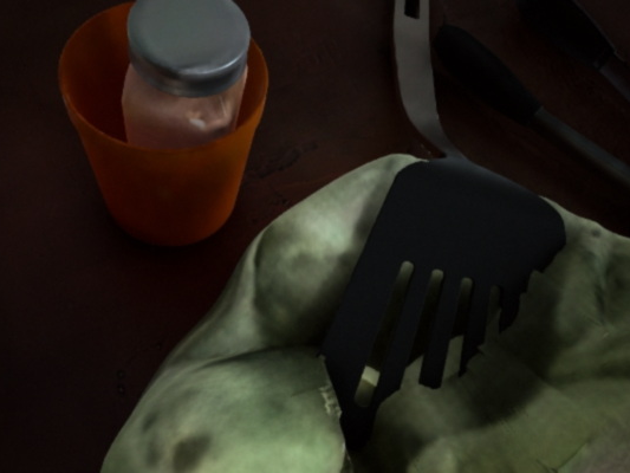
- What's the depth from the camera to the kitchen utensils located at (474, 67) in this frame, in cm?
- 36.0 cm
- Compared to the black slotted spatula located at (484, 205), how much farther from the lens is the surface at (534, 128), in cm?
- 14.4 cm
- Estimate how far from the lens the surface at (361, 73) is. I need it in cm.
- 37.5 cm
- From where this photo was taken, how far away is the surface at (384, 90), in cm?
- 37.2 cm
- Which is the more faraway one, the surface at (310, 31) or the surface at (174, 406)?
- the surface at (310, 31)
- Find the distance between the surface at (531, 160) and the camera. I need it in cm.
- 36.4 cm
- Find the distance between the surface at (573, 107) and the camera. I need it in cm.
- 39.1 cm
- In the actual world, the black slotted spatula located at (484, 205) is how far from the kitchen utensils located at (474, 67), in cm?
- 17.1 cm
